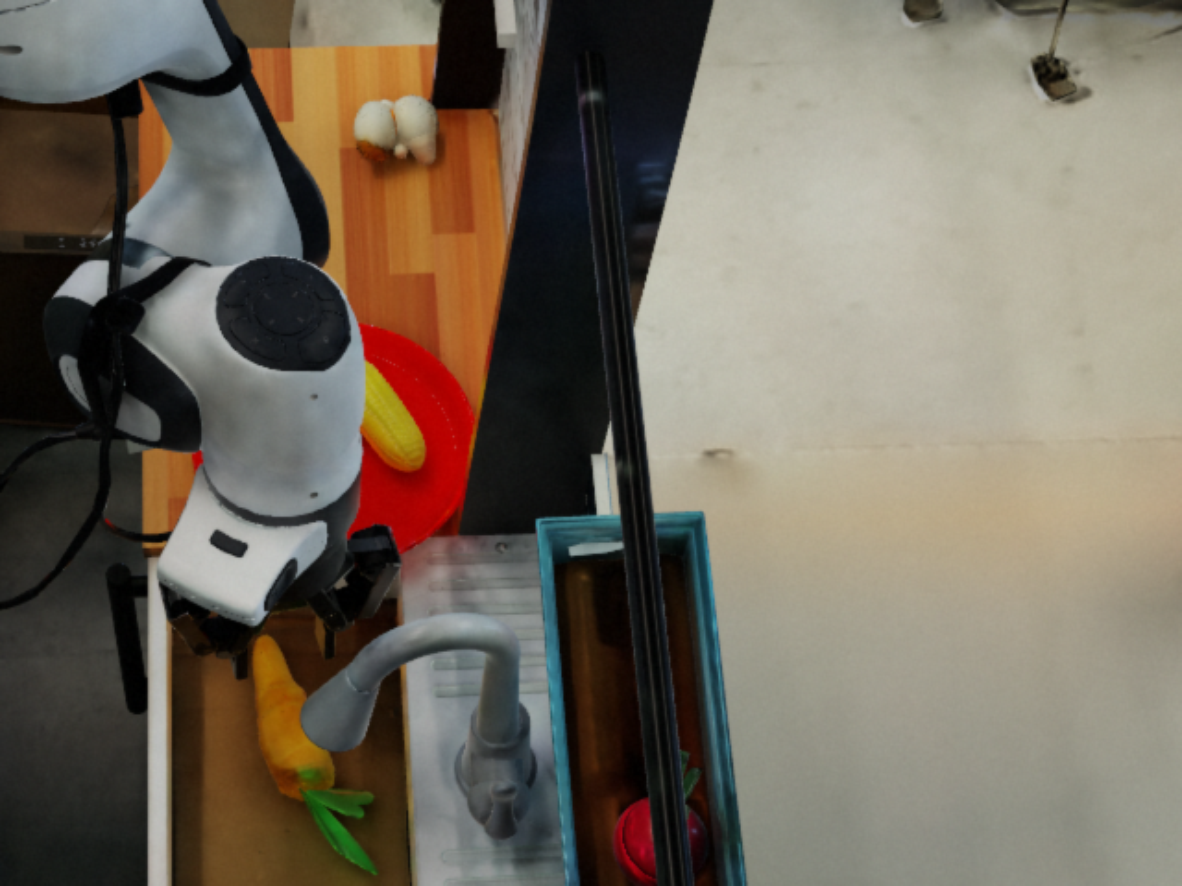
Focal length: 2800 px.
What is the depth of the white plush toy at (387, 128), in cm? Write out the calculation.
Actual span ≈ 6.0 cm
Edges: (353, 127), (439, 130)
Apparent span = √((439 − 353)² + (130 − 127)²) = 86 px
Depth = focal length × actual span / apparent span = 2800 × 6.0 / 86 = 195.3 cm
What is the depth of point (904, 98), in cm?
272.5
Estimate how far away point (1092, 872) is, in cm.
231.4
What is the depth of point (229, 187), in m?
1.515
